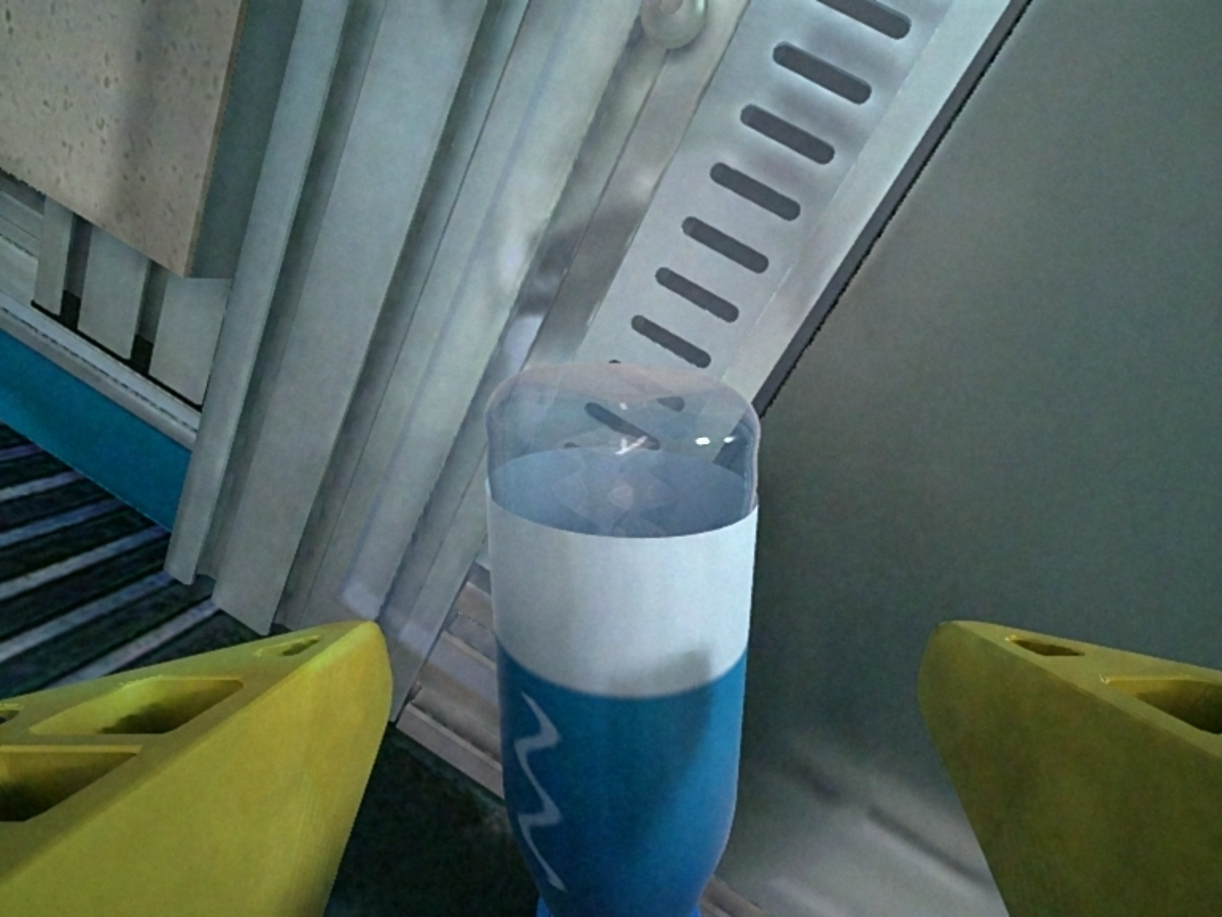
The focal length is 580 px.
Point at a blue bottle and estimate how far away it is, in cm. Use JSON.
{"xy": [637, 745], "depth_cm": 9.2}
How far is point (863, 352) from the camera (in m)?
0.112
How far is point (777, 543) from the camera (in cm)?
12.7
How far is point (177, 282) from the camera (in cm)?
17.8
